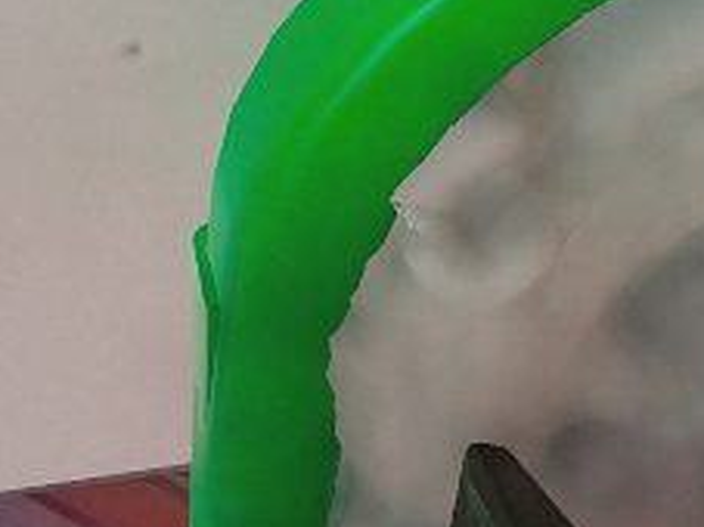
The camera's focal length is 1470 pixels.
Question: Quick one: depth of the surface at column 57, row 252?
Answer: 30.7 centimetres.

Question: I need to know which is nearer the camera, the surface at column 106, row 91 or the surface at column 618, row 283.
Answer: The surface at column 618, row 283, by the look of it.

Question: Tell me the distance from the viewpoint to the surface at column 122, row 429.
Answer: Maybe 37.4 centimetres.

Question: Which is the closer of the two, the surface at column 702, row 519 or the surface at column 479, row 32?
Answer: The surface at column 479, row 32 is in front.

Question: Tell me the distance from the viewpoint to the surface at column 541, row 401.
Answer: Roughly 14.9 centimetres.

